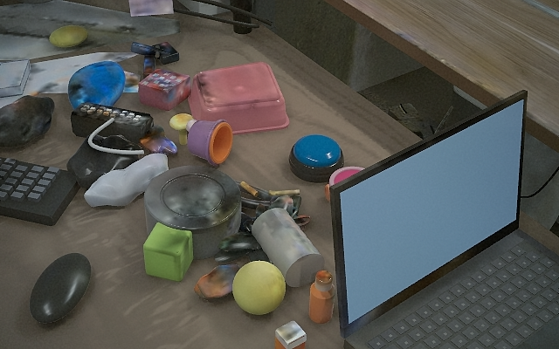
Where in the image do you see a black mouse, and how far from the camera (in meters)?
(52, 299), 0.956 meters

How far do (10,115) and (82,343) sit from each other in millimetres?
449

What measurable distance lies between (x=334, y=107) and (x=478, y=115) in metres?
0.424

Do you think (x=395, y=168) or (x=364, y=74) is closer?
(x=395, y=168)

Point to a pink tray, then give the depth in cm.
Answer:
(238,105), 125.9 cm

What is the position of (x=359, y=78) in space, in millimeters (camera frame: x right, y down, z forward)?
(269, -325, 2681)

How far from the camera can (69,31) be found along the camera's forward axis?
1.456 meters

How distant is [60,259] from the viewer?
1.009 metres

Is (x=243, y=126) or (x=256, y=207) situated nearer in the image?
(x=256, y=207)

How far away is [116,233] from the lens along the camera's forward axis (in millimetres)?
1095

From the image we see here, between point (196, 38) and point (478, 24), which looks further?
point (196, 38)

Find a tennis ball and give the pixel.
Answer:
(255,295)

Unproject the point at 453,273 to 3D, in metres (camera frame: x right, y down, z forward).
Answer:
(0.226, 0.129, 1.033)

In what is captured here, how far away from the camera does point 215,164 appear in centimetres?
120.3

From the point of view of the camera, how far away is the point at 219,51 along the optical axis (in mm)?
1482

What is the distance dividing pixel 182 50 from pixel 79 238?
1.694 ft

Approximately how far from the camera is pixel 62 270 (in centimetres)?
98.9

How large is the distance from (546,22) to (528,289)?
0.507m

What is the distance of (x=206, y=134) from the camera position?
1179 mm

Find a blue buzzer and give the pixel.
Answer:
[320,158]

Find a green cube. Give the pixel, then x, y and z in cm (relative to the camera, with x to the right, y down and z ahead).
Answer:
[170,244], at (-13.7, 8.9, 100.4)

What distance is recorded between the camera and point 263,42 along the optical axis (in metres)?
1.512
